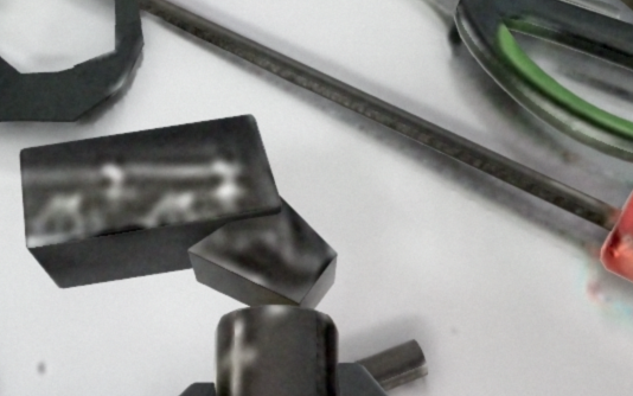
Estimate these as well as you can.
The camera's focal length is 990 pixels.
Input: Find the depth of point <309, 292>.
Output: Point <309, 292> appears at a camera distance of 4.9in.
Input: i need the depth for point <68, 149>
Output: Point <68, 149> is at a depth of 5.1in.
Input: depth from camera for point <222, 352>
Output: The image puts point <222, 352> at a depth of 4.9in.
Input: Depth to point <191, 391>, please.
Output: The depth at point <191, 391> is 4.6in.
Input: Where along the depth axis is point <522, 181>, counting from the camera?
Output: Point <522, 181> sits 8.8in from the camera.
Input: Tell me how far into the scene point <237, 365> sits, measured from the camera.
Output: Looking through the camera, point <237, 365> is about 4.8in away.
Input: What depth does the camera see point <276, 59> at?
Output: From where the picture was taken, point <276, 59> is about 9.4in away.
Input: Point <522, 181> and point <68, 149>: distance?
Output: Measured point to point, point <522, 181> and point <68, 149> are 4.8in apart.
